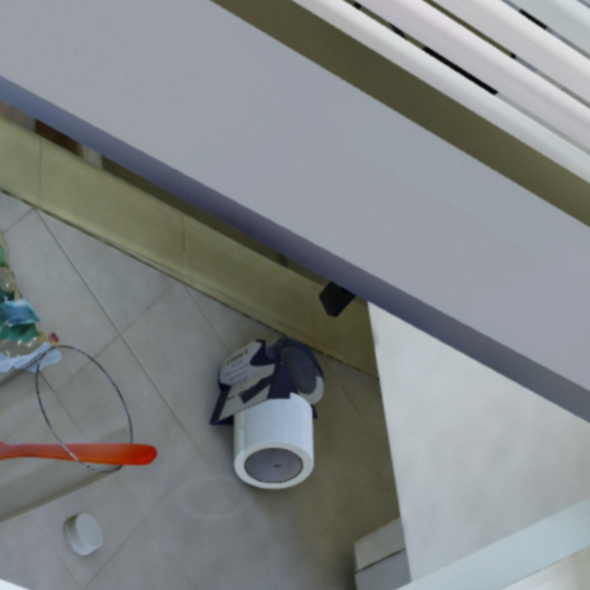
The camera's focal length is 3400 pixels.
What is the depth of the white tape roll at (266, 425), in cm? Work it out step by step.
Physical size ≈ 5.6 cm
Opposite edges: (233, 440), (312, 440)
Apparent size = 312 - 233 = 79 px
Distance = focal length × physical size / apparent size = 3400 × 5.6 / 79 = 241.0 cm
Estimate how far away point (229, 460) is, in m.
2.453
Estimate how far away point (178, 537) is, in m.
2.360
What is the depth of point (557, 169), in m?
1.378
